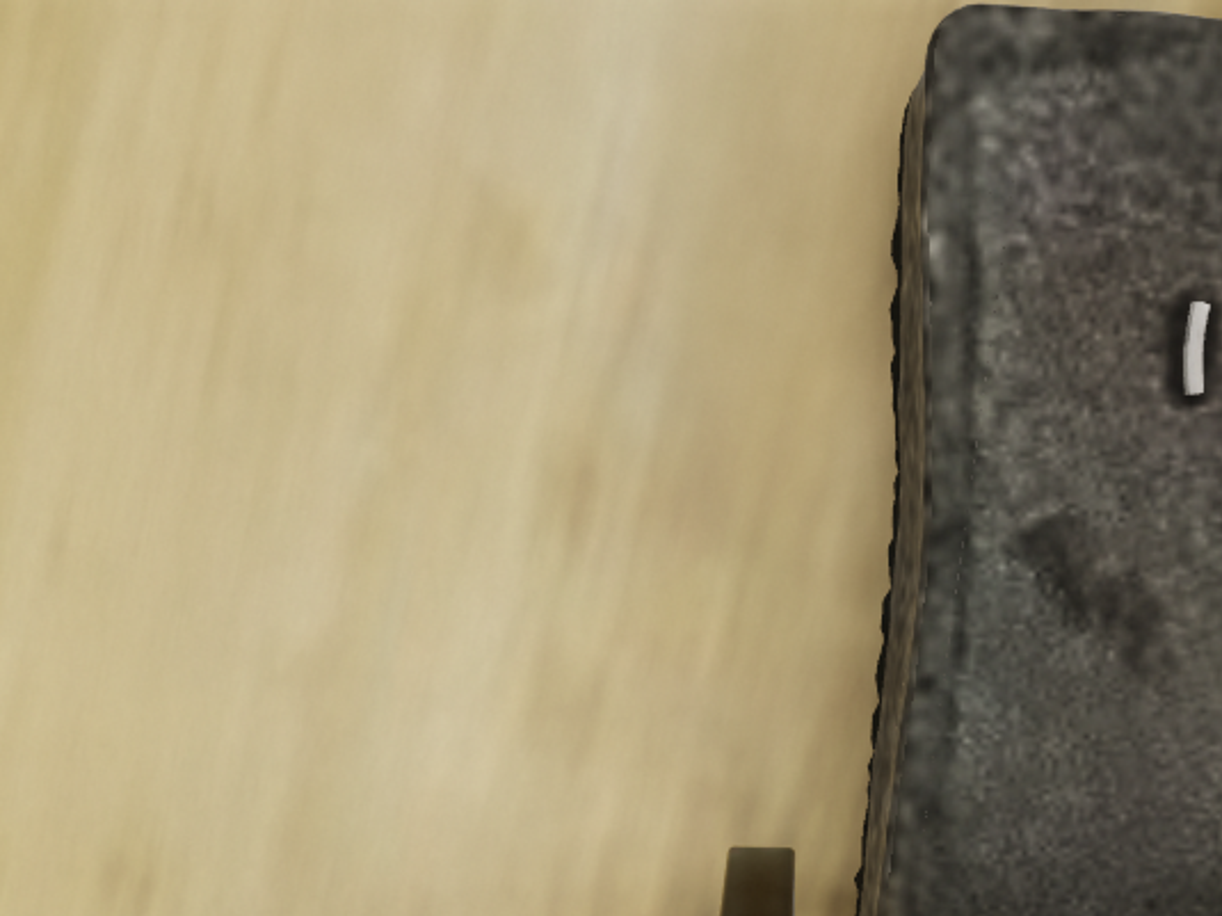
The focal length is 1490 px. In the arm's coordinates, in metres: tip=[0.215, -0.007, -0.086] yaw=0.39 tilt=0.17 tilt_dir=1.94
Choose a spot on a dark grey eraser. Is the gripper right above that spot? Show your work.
Dark grey eraser: pixel (1035, 405)
Going straight down, the gripper lands at: (1082, 888)
Gap right in the picture ≈ -0.009 m
Gap up in the picture ≈ 0.057 m
Picture right, in the arm's axes = (cos(yaw), sin(yaw)) = (cos(0.39), sin(0.39)) = (0.925, 0.380)
Picture up, in the arm's axes = (-sin(yaw), cos(yaw)) = (-0.380, 0.925)
Move = gap right × picture right + gap up × picture up = -0.009 × (0.925, 0.380) + 0.057 × (-0.380, 0.925) = (-0.030, 0.049) m
Goal = tip + move = (0.215, -0.007) + (-0.030, 0.049) = (0.185, 0.042) m
Distance to move = √((-0.030)² + 0.049²) = 0.057 m
Lined up (within 0.02 m)? 0.057 ≥ 0.02, so no
